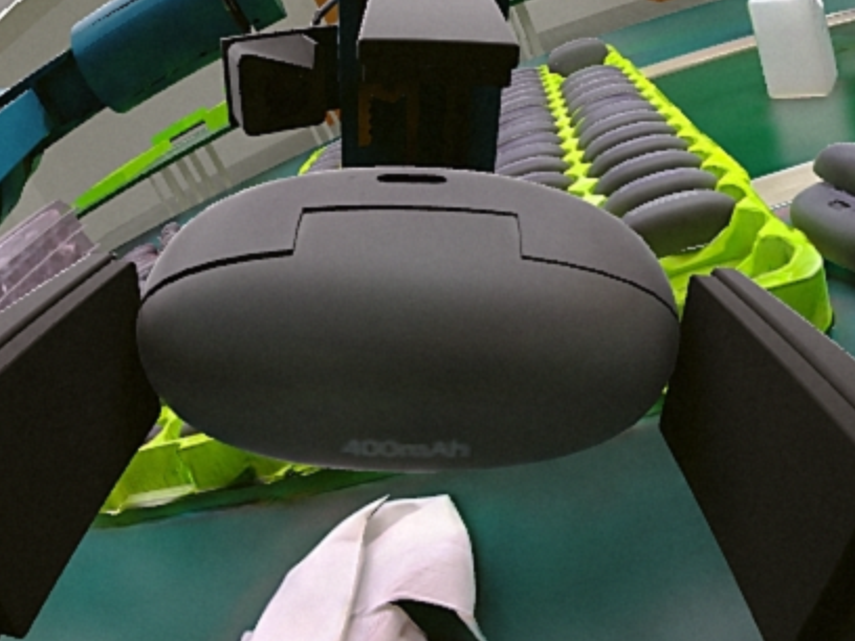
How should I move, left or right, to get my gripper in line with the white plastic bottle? Right
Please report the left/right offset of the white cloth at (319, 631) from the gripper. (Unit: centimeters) 3.1 centimetres left
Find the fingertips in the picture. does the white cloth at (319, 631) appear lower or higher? Lower
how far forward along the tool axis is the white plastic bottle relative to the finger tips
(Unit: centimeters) 35.7 centimetres
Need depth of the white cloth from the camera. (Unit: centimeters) 17.5 centimetres
